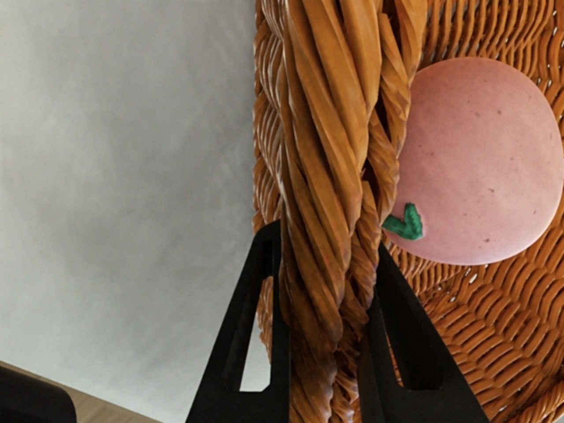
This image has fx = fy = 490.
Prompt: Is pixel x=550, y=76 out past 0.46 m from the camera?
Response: No.

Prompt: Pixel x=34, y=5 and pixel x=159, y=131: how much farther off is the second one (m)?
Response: 0.039

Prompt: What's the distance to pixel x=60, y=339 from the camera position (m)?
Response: 0.194

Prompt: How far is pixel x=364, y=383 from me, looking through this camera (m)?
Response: 0.092

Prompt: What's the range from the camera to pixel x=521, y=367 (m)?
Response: 0.246

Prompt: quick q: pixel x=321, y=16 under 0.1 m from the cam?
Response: Yes.

